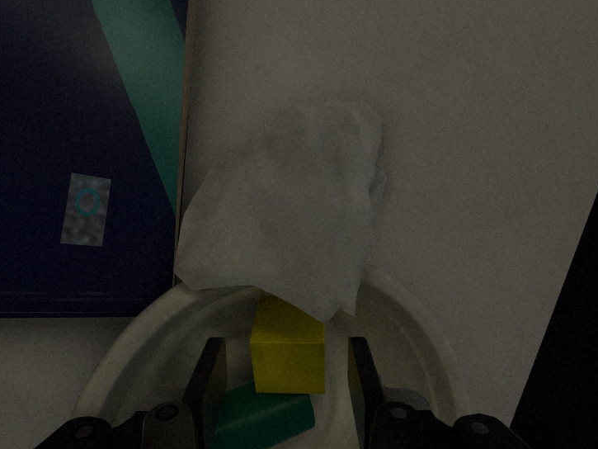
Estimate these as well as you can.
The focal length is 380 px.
Operator: Work out how far the crumpled napkin near (329, 180) is from the camera's viewpoint. Measure in millimeters. Number only.
Robot: 138
Operator: What's the distance to the spot at (158, 92) from the camera position? Measure in millimeters. Number only.
Robot: 145
Operator: Need depth of the spot at (117, 69) from the camera. Measure in millimeters. Number only.
Robot: 141
Operator: Which of the spot at (496, 222) and the spot at (207, 92) is the camera farther from?
Robot: spot at (496, 222)
Operator: Looking at this photo, what's the depth of the spot at (597, 172)? Measure in millimeters. Number only.
Robot: 275
Operator: Please tell me the depth of the spot at (61, 345) as seen from the camera. Measure in millimeters. Number only.
Robot: 168
